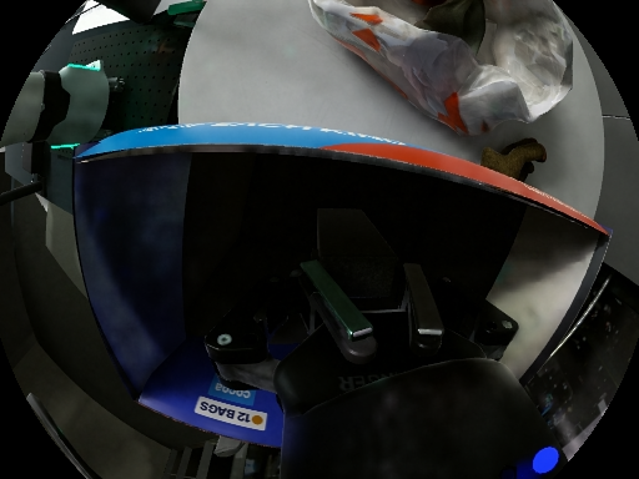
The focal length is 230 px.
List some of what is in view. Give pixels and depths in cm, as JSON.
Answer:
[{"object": "dark grey block", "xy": [340, 237], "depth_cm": 16.7}]

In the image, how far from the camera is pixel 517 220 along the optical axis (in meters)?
0.134

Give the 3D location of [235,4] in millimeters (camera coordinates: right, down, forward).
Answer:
(-110, -306, 171)

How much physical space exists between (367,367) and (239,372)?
46mm

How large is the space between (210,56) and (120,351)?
12.35 inches

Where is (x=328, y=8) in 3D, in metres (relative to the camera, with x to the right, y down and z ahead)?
(0.008, -0.199, 0.126)

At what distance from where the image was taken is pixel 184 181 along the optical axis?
0.098 meters

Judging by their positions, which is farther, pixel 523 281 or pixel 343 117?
pixel 343 117

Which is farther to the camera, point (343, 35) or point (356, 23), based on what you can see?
point (343, 35)

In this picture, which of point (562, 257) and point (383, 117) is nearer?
point (562, 257)

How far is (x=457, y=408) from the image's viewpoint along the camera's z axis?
0.028 m

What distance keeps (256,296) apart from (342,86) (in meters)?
0.243

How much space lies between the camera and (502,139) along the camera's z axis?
0.239 metres

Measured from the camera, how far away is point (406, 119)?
23.7cm

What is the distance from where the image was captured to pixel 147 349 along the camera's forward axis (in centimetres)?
9.4

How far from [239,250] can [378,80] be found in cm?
26.2

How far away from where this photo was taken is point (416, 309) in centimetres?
8.3

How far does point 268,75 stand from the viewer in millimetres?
217
